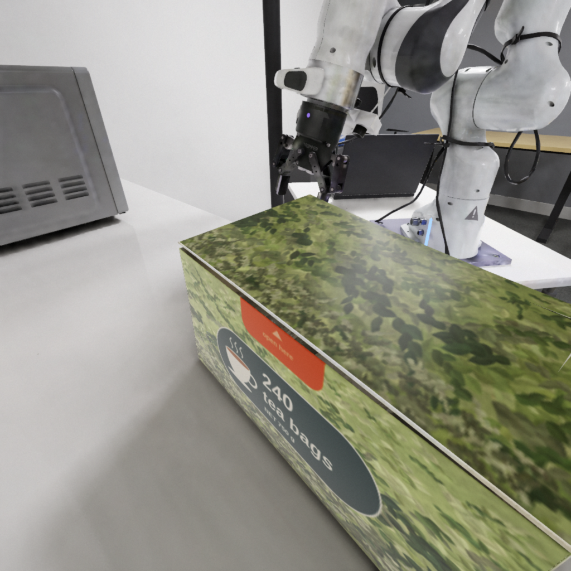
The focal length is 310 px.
Say the depth of the green tea box at (315, 272). No need to be exact. 20cm
Camera distance of the spot at pixel (95, 187)? No need to be exact. 57cm
Less than 300cm between the lens and the spot at pixel (14, 16)? Return a boolean. true
how far away is the spot at pixel (10, 30) from the camera in this shot
No need to be exact. 141cm
